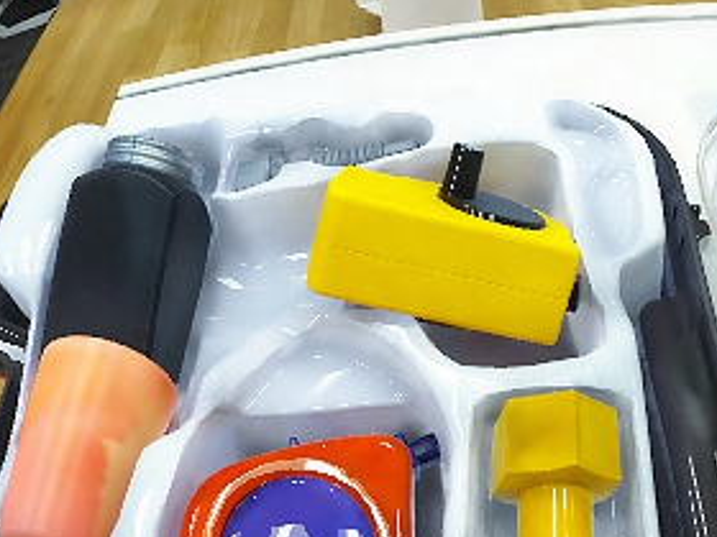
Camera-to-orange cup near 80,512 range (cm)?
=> 15.5
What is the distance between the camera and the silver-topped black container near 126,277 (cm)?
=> 19.2
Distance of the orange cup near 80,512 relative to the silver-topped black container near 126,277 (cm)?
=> 6.5
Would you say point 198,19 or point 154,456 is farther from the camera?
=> point 198,19
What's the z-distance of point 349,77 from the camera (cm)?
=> 31.4
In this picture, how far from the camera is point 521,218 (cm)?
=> 17.8
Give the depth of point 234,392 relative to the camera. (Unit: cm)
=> 17.7
